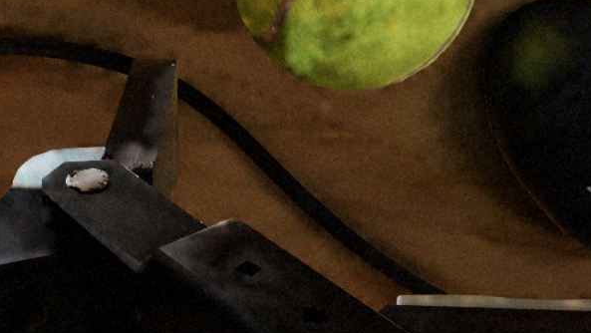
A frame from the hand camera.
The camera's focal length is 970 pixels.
Which of pixel (x=275, y=259) or pixel (x=214, y=1) is the shorter distance from the camera?
=> pixel (x=275, y=259)
Find the distance between pixel (x=283, y=319) and the camera. Measure in cm. Number only.
=> 8.7
Estimate the real-world distance between pixel (x=259, y=71) and pixel (x=420, y=104). Measure in cm. Number only.
=> 5.4
How far from the camera would you say pixel (x=304, y=182) is, in cm? Number only.
=> 34.4
If you stretched a string from pixel (x=283, y=319) straight to pixel (x=184, y=165), how long would it be, in cm? Number only.
=> 25.3
Pixel (x=259, y=71) — depth, in cm? Number only.
=> 31.1
